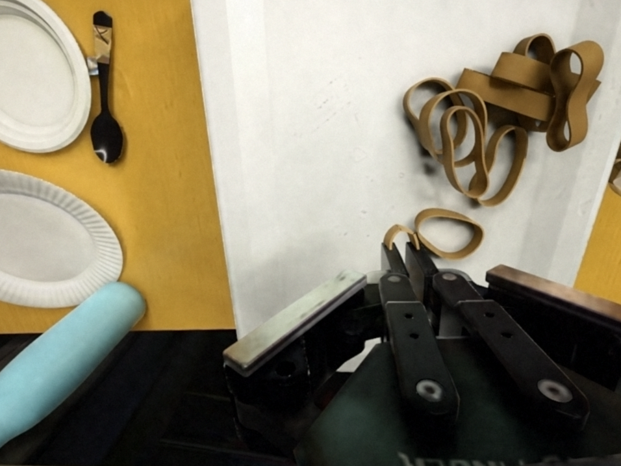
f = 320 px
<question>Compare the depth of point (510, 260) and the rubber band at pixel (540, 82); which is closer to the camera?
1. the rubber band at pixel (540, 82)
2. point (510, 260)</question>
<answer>1</answer>
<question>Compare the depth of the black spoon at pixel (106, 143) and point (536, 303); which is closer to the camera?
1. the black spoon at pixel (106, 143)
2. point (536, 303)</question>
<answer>2</answer>
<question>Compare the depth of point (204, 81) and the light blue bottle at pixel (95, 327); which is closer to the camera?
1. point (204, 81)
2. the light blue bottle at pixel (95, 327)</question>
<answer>1</answer>
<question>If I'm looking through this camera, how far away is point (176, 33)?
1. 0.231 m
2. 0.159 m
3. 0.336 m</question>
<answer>3</answer>
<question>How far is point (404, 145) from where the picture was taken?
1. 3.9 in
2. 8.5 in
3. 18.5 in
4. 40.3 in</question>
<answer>2</answer>
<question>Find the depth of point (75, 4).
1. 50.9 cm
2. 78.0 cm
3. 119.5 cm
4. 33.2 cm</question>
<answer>4</answer>
